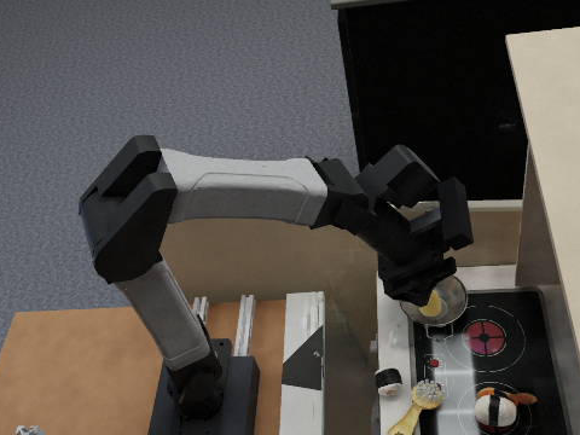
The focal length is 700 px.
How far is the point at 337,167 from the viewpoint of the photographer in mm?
812

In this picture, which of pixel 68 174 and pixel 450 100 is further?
pixel 68 174

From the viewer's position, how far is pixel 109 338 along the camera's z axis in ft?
3.79

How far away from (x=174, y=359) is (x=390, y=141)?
2.175 ft

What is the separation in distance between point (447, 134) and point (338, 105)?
1.07 m

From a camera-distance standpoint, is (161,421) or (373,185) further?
(161,421)

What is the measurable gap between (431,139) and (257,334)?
50.6cm

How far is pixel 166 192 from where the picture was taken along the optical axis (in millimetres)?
657

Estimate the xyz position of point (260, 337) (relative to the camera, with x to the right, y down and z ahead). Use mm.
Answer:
(-47, 190, 1106)

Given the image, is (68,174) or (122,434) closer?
(122,434)

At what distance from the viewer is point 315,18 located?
271.5 cm

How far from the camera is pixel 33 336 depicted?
1.19m

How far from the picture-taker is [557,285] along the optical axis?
3.315ft

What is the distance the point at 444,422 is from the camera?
2.963ft

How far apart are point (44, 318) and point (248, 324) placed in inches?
14.84

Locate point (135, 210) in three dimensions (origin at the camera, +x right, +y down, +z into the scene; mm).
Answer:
(-145, -6, 658)

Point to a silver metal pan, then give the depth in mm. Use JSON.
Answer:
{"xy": [457, 302], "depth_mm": 1008}

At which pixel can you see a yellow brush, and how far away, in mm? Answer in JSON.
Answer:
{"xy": [425, 400], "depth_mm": 910}

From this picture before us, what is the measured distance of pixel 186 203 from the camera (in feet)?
2.28
